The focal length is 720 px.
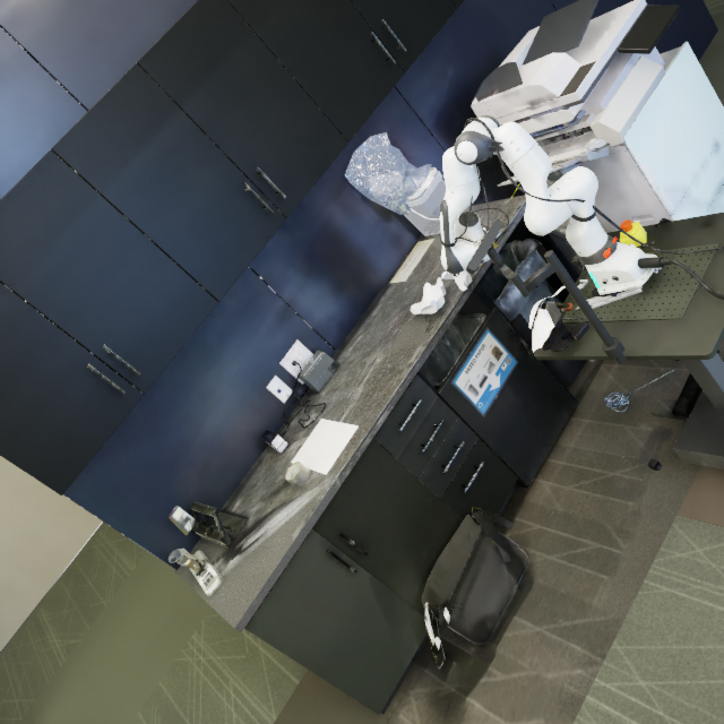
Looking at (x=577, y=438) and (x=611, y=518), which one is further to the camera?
(x=577, y=438)

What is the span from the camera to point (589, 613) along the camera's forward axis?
101.17 inches

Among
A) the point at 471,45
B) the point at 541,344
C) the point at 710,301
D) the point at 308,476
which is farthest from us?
the point at 471,45

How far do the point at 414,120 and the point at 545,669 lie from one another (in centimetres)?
245.7

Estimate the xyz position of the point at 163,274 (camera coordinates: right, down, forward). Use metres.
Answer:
(-0.699, -0.309, 2.548)

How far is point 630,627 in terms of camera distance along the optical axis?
243.5 centimetres

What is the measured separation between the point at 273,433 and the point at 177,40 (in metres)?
1.533

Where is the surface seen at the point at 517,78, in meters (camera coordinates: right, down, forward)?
(0.663, -1.208, 3.086)

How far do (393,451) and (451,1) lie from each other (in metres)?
1.978

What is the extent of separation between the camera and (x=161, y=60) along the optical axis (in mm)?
2506

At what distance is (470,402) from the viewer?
2943 mm

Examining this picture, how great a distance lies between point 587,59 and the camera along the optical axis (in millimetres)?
3024

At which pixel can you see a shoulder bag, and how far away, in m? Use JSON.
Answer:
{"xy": [463, 578], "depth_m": 2.824}

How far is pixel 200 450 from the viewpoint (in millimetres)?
2987

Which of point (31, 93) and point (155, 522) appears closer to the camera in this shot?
point (31, 93)

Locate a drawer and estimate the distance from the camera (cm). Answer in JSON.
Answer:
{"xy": [396, 425], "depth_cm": 275.8}

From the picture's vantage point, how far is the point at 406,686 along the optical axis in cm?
291.6

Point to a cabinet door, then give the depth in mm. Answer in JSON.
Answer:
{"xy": [502, 371], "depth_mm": 3030}

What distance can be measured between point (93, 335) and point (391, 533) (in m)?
1.307

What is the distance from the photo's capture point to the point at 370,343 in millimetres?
3131
